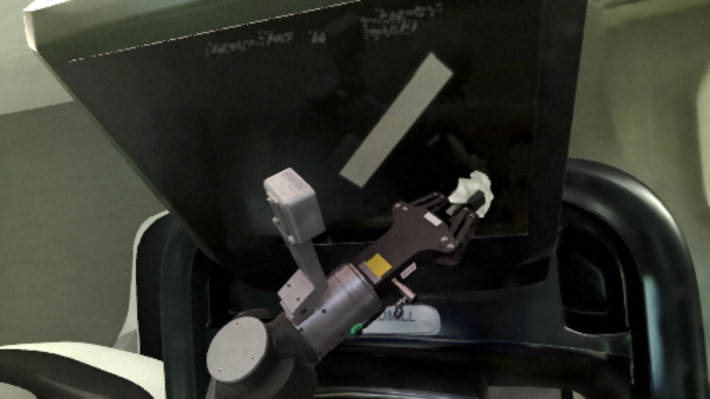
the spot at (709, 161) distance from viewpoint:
1471 millimetres
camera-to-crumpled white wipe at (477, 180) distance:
436 millimetres
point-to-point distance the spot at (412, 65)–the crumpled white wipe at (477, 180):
141 millimetres
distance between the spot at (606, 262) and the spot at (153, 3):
731 millimetres
